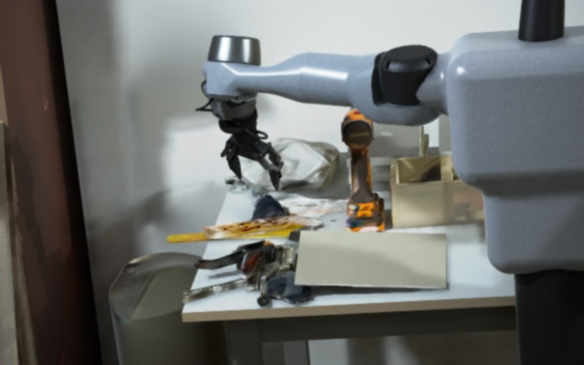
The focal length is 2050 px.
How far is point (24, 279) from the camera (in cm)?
429.6
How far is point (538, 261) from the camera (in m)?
3.361
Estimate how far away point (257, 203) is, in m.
4.094
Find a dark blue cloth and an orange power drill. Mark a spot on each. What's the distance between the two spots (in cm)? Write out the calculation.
Dark blue cloth: at (298, 294), depth ~ 364.0 cm
Orange power drill: at (367, 215), depth ~ 394.6 cm
Offset in the image plane ~ 18.9 cm
Depth offset = 394.6 - 364.0 = 30.6 cm
Total distance = sqrt(offset in the image plane**2 + depth offset**2) = sqrt(18.9**2 + 30.6**2) = 36.0 cm
